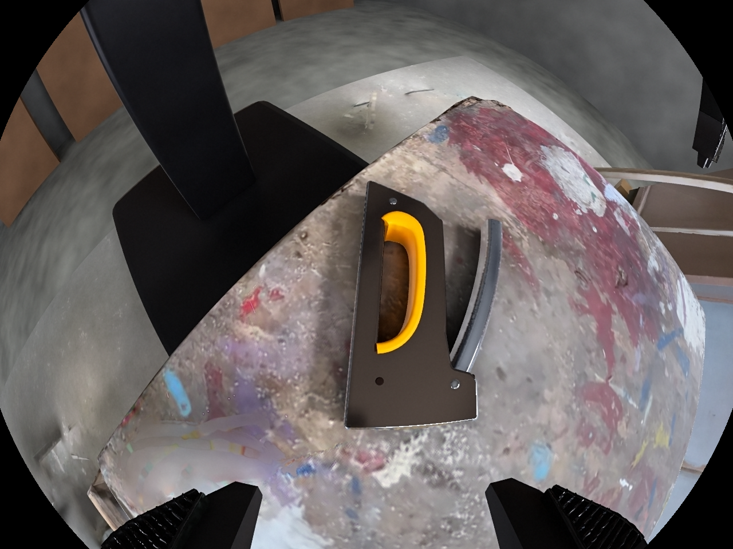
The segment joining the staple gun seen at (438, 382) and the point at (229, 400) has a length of 0.134 m.
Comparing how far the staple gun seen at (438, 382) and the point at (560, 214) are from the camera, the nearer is the staple gun seen at (438, 382).
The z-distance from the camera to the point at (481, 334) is 0.155 m.
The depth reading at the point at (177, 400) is 0.144 m.
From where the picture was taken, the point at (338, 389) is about 0.158 m away.
